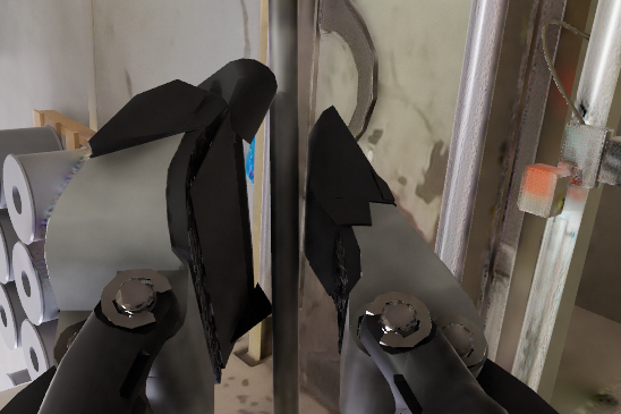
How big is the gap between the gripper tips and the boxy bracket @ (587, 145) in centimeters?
34 centimetres.
